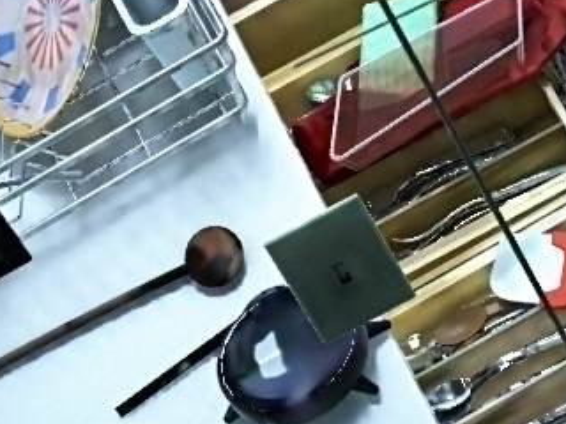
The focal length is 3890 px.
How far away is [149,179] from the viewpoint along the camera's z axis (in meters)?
3.378

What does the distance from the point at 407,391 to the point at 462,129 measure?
440 millimetres

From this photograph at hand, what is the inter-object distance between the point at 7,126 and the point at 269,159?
0.249m

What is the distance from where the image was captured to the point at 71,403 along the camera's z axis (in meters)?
3.255

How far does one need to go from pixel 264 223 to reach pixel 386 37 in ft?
1.096

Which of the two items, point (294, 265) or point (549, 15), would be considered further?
point (549, 15)

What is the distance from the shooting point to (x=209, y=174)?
3356 millimetres

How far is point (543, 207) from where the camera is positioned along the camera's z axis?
11.106 ft

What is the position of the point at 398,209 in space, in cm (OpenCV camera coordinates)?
(10.4, -0.2, 350.1)

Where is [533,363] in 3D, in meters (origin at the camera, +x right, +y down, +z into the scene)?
(0.216, 0.131, 3.362)

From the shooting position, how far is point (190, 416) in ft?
10.499

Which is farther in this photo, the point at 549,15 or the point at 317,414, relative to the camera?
the point at 549,15

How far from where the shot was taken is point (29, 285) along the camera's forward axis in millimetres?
3354

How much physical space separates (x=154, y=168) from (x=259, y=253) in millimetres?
156

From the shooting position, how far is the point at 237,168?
3347 mm

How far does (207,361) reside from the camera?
3229 millimetres

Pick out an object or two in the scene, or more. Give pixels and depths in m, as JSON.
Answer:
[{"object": "silver utensil", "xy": [559, 410], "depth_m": 3.279}, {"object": "brown wooden spoon", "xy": [218, 262], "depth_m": 3.270}]
